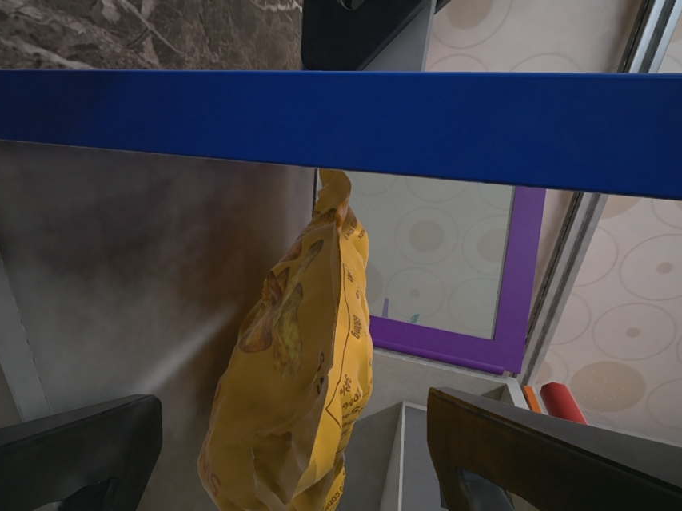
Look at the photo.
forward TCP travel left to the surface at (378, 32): 0.016 metres
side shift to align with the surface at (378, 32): 0.022 metres right
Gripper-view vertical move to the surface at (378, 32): up
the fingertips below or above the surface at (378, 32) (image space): below
